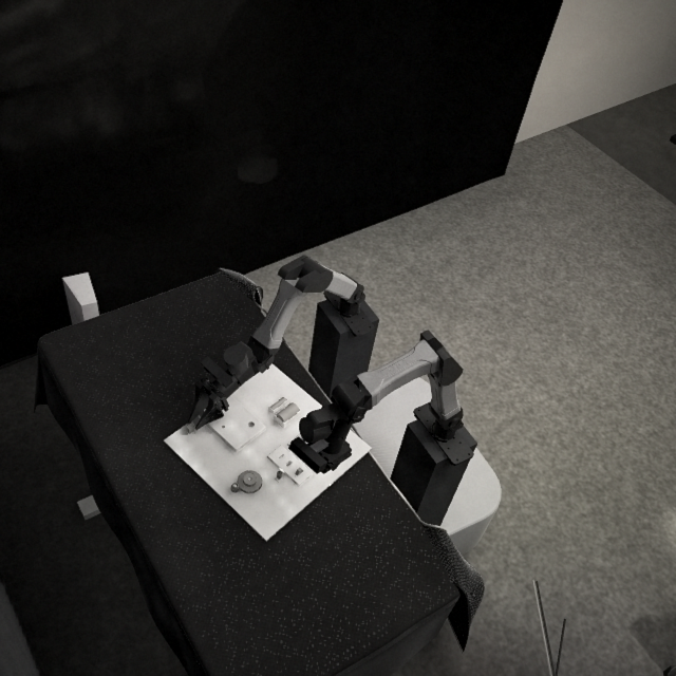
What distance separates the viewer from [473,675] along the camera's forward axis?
2502 millimetres

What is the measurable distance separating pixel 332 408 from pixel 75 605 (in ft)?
4.405

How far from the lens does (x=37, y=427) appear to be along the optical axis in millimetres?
2914

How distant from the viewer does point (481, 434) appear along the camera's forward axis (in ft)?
10.252

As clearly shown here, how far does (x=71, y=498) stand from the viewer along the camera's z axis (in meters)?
2.744

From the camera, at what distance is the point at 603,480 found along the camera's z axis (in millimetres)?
3050

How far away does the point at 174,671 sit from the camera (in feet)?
7.897

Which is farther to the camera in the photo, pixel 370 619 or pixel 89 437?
pixel 89 437

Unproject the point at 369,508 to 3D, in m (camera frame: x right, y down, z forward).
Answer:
(0.078, 0.427, 1.957)

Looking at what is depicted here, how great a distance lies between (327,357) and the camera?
2.471 metres

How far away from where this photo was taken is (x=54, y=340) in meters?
2.190

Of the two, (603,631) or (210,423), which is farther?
(603,631)

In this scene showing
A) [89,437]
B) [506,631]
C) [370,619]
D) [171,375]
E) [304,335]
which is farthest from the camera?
[304,335]

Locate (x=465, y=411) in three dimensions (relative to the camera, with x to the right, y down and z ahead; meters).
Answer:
(0.520, 0.300, 3.192)

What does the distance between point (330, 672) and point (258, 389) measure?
30.38 inches

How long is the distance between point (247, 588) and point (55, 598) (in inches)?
40.97

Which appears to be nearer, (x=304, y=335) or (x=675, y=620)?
(x=675, y=620)

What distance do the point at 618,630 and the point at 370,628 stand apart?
1303mm

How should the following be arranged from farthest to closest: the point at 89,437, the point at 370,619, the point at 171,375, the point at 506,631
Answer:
1. the point at 506,631
2. the point at 171,375
3. the point at 89,437
4. the point at 370,619

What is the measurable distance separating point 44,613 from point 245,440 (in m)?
1.024

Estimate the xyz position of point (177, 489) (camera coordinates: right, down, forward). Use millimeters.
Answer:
(-396, 375, 1933)

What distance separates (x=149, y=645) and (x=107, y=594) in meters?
0.226

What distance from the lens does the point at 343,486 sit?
78.36 inches
